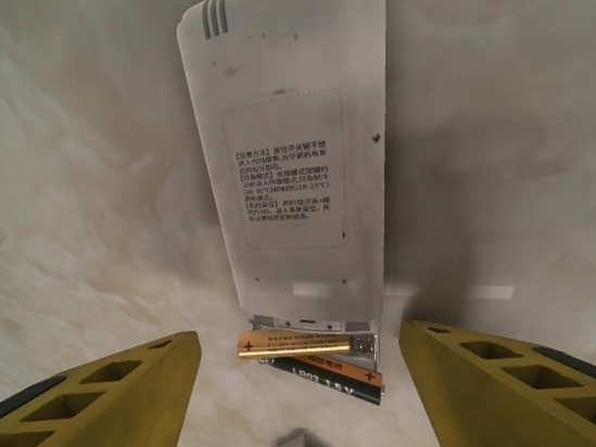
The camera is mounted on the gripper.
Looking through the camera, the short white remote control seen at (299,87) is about 5.4 centimeters away.
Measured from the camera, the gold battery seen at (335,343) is 7.8 centimeters away.
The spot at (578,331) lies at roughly 7.2 centimeters from the camera.
